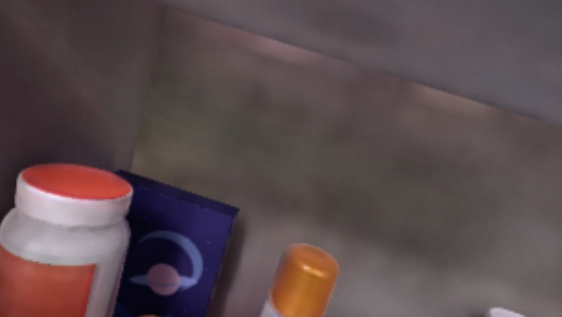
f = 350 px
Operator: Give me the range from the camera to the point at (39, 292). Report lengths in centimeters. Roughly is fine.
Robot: Close to 15 cm.
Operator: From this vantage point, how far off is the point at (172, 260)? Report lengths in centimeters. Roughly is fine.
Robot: I'd estimate 26 cm.
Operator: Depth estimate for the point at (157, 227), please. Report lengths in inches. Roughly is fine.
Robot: Depth: 10 in.
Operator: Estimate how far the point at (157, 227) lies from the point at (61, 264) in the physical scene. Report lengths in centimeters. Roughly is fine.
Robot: Looks like 10 cm.
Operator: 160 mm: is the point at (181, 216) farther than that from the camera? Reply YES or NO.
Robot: YES
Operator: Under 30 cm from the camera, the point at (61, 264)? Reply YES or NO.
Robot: YES
